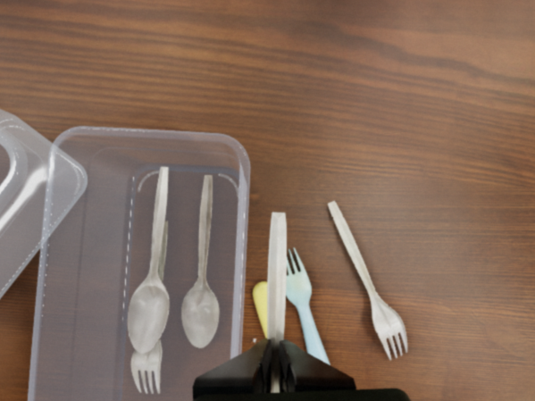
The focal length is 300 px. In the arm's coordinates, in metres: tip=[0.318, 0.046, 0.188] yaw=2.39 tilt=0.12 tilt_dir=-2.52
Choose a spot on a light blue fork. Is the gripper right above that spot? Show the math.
Light blue fork: pixel (296, 292)
Where the gripper would land: (273, 292)
Offset right in the image: about 0.021 m
Offset up in the image: about 0.002 m
Image right, in the arm's axes = (cos(yaw), sin(yaw)) = (cos(2.39), sin(2.39)) = (-0.731, 0.683)
Image up, in the arm's axes = (-sin(yaw), cos(yaw)) = (-0.683, -0.731)
Move = offset right * image right + offset up * image up = 0.021 * (-0.731, 0.683) + 0.002 * (-0.683, -0.731) = (-0.017, 0.013) m
Target = tip + move = (0.318, 0.046) + (-0.017, 0.013) = (0.301, 0.059) m
Length of the move = sqrt((-0.017)^2 + 0.013^2) = 0.021 m
Lined up (within 0.02 m)? 0.021 >= 0.02, so no
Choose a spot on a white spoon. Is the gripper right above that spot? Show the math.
White spoon: pixel (197, 324)
Where the gripper would land: (273, 292)
Offset right in the image: about -0.071 m
Offset up in the image: about -0.025 m
Image right, in the arm's axes = (cos(yaw), sin(yaw)) = (cos(2.39), sin(2.39)) = (-0.731, 0.683)
Image up, in the arm's axes = (-sin(yaw), cos(yaw)) = (-0.683, -0.731)
Move = offset right * image right + offset up * image up = -0.071 * (-0.731, 0.683) + (-0.025) * (-0.683, -0.731) = (0.069, -0.030) m
Target = tip + move = (0.318, 0.046) + (0.069, -0.030) = (0.387, 0.016) m
Length of the move = sqrt(0.069^2 + (-0.030)^2) = 0.075 m
Lined up (within 0.02 m)? 0.075 >= 0.02, so no
